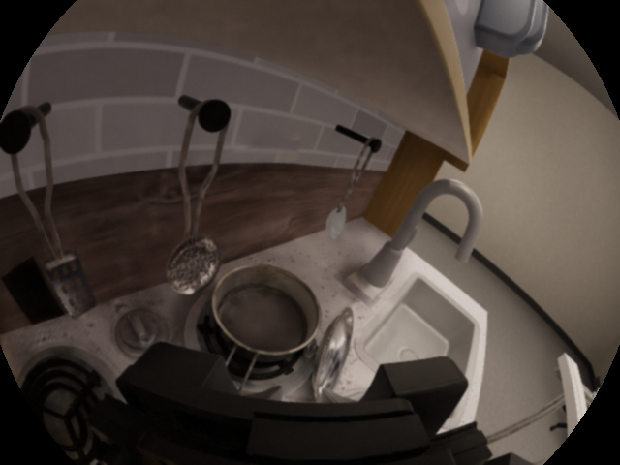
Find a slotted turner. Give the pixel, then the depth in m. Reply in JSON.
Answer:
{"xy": [56, 263], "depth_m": 0.075}

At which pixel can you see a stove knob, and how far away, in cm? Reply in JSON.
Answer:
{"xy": [136, 337], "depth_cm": 14.1}

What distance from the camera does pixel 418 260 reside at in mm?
461

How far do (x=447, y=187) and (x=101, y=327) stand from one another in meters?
0.40

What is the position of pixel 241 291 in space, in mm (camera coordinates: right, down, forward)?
(-70, 60, 222)

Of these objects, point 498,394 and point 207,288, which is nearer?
point 207,288

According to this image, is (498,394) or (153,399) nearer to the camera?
(153,399)

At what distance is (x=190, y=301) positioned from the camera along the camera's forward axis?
0.682 feet

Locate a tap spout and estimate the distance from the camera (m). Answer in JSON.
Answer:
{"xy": [467, 197], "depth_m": 0.214}

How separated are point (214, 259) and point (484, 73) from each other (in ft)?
1.80

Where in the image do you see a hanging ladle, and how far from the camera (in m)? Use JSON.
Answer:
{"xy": [335, 220], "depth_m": 0.317}

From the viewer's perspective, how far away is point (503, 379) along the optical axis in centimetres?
90.1

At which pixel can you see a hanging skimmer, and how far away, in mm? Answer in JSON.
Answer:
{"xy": [181, 172], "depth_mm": 110}

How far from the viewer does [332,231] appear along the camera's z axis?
314mm

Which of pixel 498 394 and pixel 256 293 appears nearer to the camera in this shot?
pixel 256 293

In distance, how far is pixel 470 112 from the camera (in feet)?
1.06

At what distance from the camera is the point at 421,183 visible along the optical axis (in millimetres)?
429

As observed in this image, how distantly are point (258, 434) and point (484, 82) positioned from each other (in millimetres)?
542

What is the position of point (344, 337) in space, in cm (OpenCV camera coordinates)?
(3.4, 10.5, 20.8)

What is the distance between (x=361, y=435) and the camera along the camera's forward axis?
0.03m

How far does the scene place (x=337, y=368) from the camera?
0.644 ft

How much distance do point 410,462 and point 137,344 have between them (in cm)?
21.0

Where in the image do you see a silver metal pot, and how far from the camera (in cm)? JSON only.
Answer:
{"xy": [254, 308], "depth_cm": 21.0}
